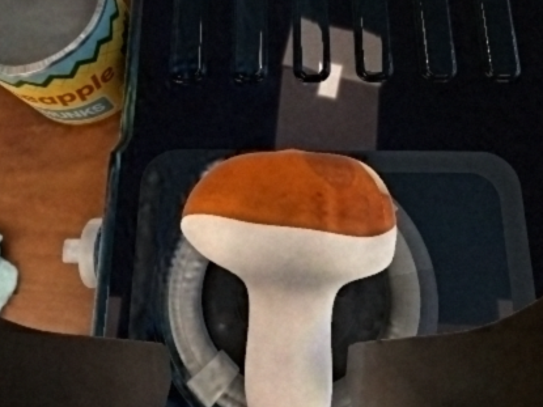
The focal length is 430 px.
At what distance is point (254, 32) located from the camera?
0.156 metres

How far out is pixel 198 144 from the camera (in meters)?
0.150

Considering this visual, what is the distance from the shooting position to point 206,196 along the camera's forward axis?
0.107 meters

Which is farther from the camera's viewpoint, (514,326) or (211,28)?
(211,28)

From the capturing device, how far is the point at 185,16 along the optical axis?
15.7 cm

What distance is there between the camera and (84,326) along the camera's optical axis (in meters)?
0.193

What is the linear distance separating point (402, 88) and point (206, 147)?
7.4cm

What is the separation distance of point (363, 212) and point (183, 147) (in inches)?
2.97

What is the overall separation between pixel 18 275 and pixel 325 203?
0.549ft

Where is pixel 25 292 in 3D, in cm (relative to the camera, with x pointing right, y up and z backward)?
(-11.3, -4.0, -19.6)

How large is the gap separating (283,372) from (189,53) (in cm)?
11.3

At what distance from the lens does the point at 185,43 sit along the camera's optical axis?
0.155 m

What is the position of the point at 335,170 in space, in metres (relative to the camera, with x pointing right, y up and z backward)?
(0.015, 0.008, -0.100)

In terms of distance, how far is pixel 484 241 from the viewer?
14.7cm

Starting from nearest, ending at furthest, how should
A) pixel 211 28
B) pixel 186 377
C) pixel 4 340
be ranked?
pixel 4 340, pixel 186 377, pixel 211 28

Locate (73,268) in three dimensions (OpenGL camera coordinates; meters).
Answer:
(-0.091, -0.030, -0.197)

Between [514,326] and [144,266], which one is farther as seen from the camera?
[144,266]

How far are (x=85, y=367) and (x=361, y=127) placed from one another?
0.119m

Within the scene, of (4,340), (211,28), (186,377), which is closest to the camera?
(4,340)

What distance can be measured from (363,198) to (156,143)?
8.2 cm

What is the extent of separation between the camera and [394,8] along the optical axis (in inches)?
6.28

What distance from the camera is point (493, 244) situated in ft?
0.481

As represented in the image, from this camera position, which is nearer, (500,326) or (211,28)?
(500,326)
